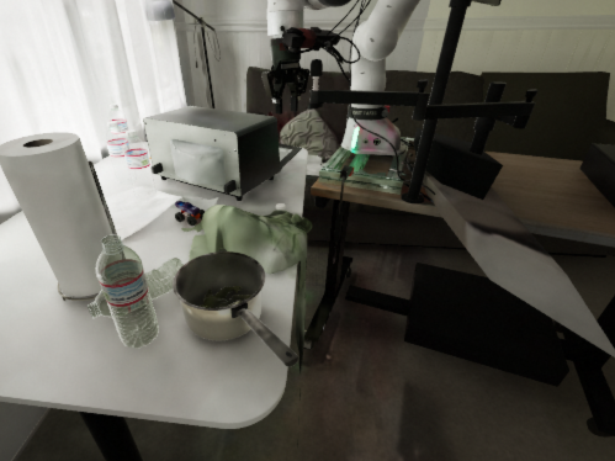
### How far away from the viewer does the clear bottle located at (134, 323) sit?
51.6 cm.

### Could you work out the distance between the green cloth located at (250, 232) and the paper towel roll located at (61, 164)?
38.0 cm.

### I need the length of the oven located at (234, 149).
45.9 cm.

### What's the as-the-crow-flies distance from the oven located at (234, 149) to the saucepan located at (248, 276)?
41.0 cm.

